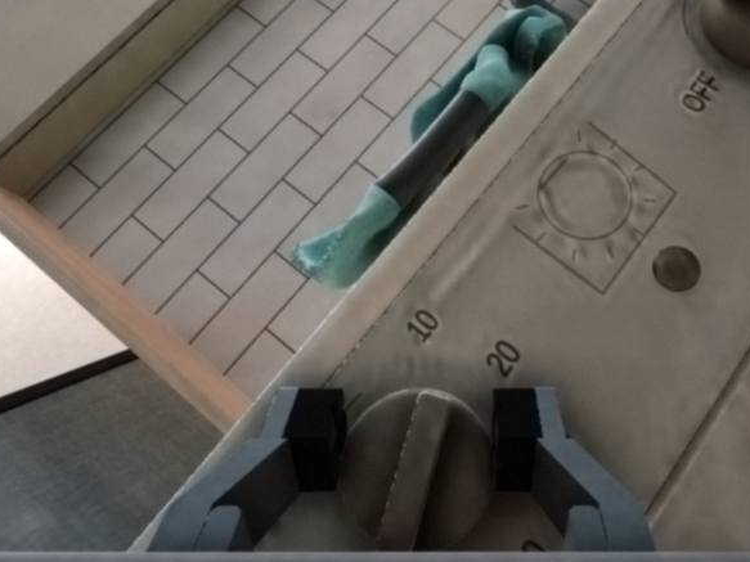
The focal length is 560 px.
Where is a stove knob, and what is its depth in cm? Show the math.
Location: (435, 440)
Endpoints: (339, 470), (493, 470)
Apparent size = 493 - 339 = 154 px
True size ≈ 3.6 cm
Depth = focal length * true size / apparent size = 560 * 3.6 / 154 = 13.1 cm
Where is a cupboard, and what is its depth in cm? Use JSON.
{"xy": [102, 4], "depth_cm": 43.8}
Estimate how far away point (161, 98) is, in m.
0.472
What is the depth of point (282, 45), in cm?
48.5
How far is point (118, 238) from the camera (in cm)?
43.9
